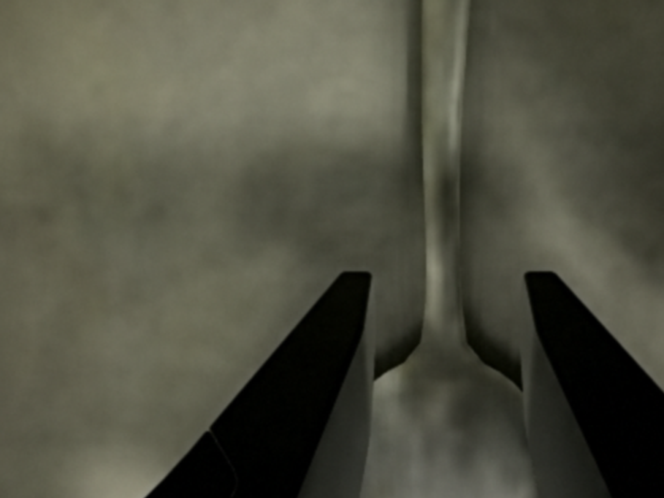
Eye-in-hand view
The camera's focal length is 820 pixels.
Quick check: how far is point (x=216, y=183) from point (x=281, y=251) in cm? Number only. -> 1.5
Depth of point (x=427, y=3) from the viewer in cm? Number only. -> 12.5
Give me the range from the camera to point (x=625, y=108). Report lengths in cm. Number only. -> 12.5
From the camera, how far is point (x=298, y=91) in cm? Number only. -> 13.4
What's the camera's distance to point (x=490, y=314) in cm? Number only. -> 13.3
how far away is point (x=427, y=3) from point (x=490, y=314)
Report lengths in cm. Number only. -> 5.1
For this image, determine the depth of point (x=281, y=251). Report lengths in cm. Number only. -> 13.8
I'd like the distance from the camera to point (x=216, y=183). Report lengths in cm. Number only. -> 13.8
